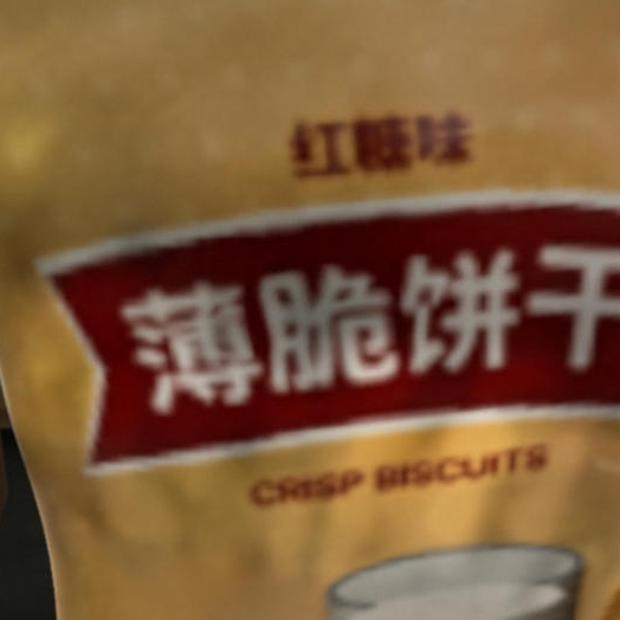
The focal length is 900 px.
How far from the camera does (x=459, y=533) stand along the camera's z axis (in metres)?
0.11

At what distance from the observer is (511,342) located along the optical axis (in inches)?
3.82

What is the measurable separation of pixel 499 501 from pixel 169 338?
0.04 m

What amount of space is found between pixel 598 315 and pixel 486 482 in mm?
23

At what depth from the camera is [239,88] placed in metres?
0.09

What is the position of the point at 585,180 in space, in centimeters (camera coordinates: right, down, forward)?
(2.9, -1.3, 9.3)

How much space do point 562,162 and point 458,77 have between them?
1.4 cm

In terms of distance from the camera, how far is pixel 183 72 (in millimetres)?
91

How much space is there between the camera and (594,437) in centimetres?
10.1

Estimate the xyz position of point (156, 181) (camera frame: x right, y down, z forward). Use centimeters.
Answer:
(-1.6, -1.3, 9.3)

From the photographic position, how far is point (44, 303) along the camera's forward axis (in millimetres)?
96

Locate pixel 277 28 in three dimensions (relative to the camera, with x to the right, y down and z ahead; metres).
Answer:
(-0.003, -0.028, 0.090)

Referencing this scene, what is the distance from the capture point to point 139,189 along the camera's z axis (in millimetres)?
93

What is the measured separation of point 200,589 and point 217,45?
0.205ft

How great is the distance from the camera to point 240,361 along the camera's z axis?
0.10 meters

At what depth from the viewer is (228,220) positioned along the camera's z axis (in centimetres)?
9.3

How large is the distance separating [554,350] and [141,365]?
0.04 m
